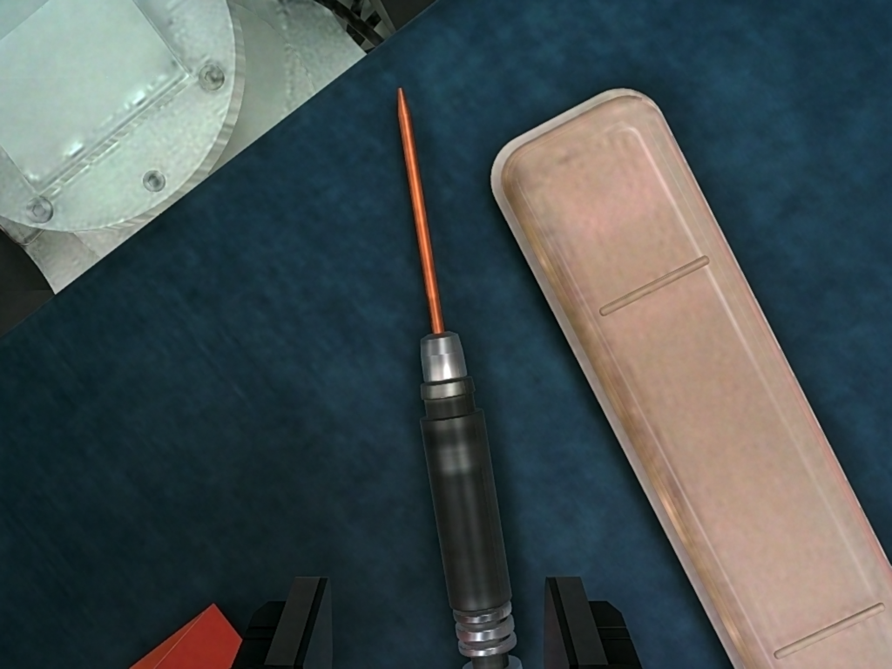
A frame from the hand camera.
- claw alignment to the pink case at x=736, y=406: 7 centimeters right, 3 centimeters up
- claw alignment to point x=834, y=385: 11 centimeters right, 3 centimeters up
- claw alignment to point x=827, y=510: 10 centimeters right, 0 centimeters up
